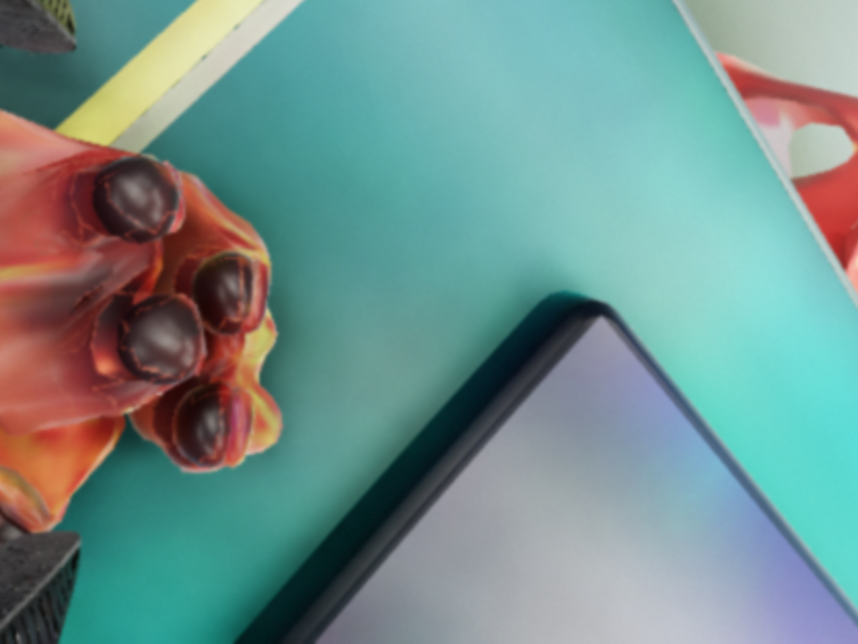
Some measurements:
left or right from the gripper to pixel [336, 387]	right
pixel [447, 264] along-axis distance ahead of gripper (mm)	93
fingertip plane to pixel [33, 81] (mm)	21
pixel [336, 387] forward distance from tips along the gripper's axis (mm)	80
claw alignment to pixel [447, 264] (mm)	right by 67, then up by 6
